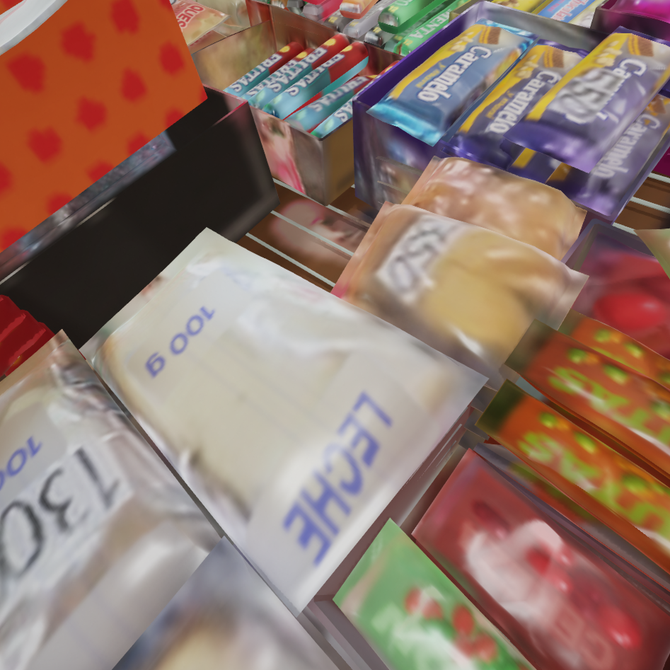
Relative to the camera, is the surface at (193, 79) nearer than the white rectangular packet at (294, 419)? Yes or no?
no
Relative to the camera, is the surface at (612, 574) nearer than the surface at (555, 278)? Yes or no?
yes
Relative to the camera, is the surface at (185, 665) nearer than the surface at (540, 605)? Yes or no?
yes
